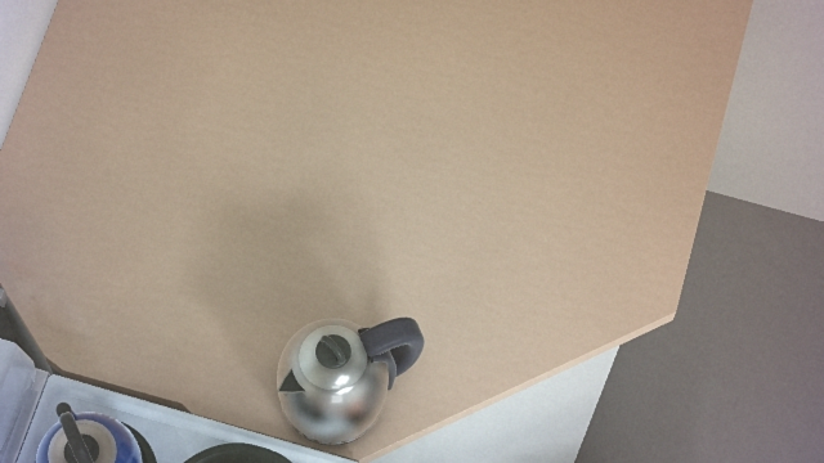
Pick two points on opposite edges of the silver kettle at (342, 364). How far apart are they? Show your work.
Physical span ≈ 16.7 cm
Edge pixels: (296, 333), (386, 395)
Span in the image = √((386 − 296)² + (395 − 333)²) = 109 px
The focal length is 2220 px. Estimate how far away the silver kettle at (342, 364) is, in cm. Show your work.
Depth = focal length × physical span / span in the image = 2220 × 16.7 / 109 = 340.1 cm
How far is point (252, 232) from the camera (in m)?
3.574
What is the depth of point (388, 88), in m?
3.680
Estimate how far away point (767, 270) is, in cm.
456.8
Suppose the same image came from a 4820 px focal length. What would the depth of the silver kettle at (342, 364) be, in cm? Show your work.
Depth = focal length × physical span / span in the image = 4820 × 16.7 / 109 = 738.5 cm
